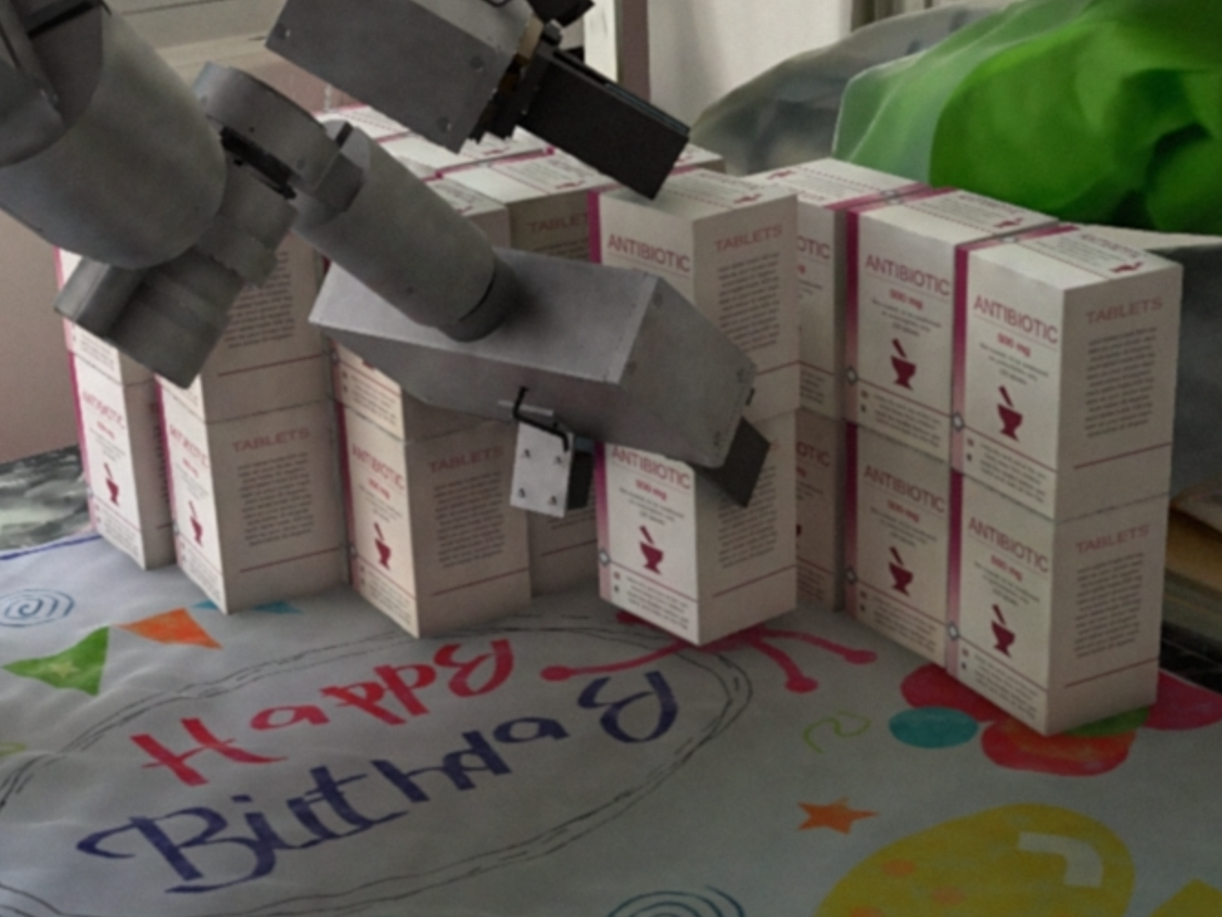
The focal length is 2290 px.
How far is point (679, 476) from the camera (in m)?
0.96
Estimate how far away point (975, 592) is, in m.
0.94
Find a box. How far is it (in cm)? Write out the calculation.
Position in the image: (125, 465)
Edge pixels: (114, 380), (139, 565)
Size in pixels = √((139 − 114)² + (565 − 380)²) = 187 px
Physical size ≈ 9.2 cm
Depth = focal length × physical size ÷ size in pixels = 2290 × 9.2 ÷ 187 = 112.7 cm
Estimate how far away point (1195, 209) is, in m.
1.03
